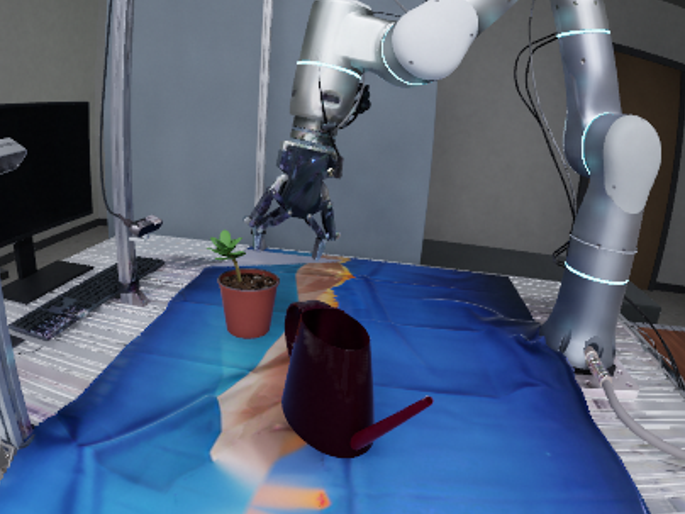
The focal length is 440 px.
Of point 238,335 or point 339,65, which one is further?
point 238,335

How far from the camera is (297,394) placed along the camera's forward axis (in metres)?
0.534

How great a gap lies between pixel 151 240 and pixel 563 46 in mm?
1232

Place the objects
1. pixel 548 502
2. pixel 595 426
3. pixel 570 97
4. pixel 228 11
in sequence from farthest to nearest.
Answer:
1. pixel 228 11
2. pixel 570 97
3. pixel 595 426
4. pixel 548 502

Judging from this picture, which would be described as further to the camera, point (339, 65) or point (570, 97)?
point (570, 97)

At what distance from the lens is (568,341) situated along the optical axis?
2.288ft

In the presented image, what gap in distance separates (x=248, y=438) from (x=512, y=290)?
0.836 metres

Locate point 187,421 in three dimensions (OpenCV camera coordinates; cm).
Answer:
(-20.1, 21.9, 52.8)

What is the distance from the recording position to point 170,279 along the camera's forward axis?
1017 mm

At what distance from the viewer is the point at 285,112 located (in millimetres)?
1220

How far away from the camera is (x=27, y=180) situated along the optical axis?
844 mm

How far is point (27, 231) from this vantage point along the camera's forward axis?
2.841 ft

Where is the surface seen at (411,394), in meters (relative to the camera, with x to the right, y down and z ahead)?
(0.108, 0.208, 0.647)

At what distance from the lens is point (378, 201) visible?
1265 millimetres

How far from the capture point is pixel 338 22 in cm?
58.3

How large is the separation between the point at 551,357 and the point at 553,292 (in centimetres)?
49.6

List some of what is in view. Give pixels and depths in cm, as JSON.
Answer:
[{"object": "black keyboard", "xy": [63, 309], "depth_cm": 74.7}, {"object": "dark red watering can", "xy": [336, 362], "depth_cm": 48.9}, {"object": "plant", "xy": [253, 294], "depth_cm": 72.8}]

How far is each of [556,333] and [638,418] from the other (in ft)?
0.704
